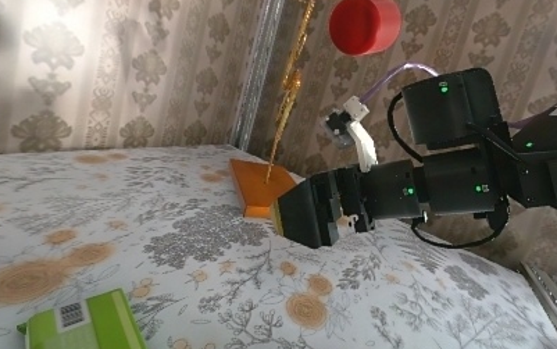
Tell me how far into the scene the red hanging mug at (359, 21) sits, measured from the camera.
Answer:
About 285 mm
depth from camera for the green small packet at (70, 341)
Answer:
About 189 mm
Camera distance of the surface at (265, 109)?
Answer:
About 760 mm
